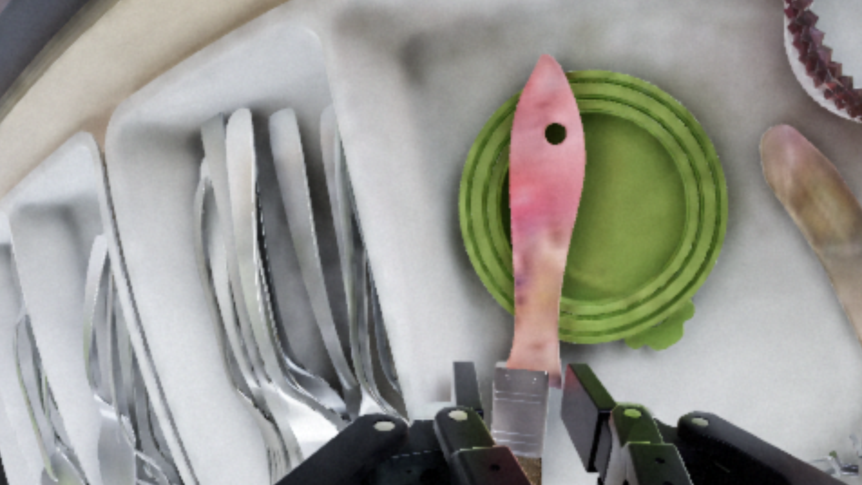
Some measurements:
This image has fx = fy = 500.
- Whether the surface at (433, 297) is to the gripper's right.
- No.
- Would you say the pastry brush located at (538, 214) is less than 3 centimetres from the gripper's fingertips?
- No.
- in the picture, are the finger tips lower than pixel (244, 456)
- No.
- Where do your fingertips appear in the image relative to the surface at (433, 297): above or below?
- In the image, the fingertips are below the surface at (433, 297).
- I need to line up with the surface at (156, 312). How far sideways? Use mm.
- Taken left-right from the claw, the surface at (156, 312) is located 150 millimetres left.
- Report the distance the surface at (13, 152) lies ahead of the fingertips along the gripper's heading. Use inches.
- Along where the gripper points, the separation between its tips and the surface at (13, 152) is 1.5 inches.
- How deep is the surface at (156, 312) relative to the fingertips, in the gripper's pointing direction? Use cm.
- Along where the gripper points, the separation between its tips and the surface at (156, 312) is 3.2 centimetres.
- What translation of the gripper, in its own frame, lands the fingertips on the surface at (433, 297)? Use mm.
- In the gripper frame, the offset from the fingertips to the surface at (433, 297) is 29 millimetres left, 29 millimetres up and 13 millimetres forward.
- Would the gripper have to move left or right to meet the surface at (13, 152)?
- Relative to the end effector, the surface at (13, 152) falls on the left.
